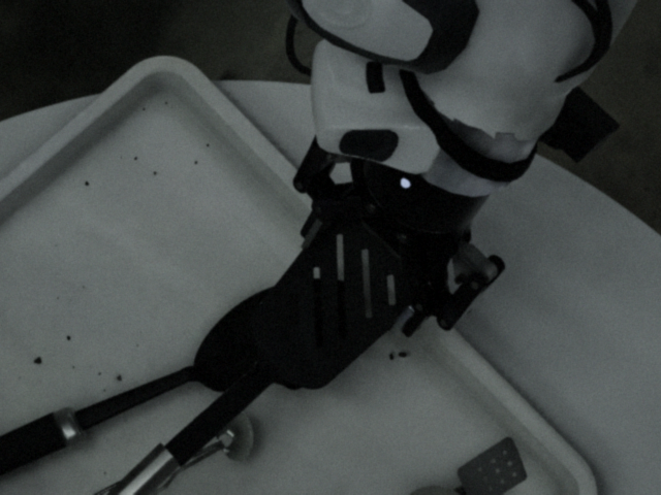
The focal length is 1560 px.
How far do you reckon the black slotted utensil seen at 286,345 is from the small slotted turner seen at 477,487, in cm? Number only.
16.6
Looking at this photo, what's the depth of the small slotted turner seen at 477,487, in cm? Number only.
105.3
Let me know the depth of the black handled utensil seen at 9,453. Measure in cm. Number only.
103.8
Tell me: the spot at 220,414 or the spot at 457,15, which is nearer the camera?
spot at 457,15
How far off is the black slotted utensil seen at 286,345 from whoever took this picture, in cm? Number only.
101.1
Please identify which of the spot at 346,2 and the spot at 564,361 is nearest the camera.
spot at 346,2
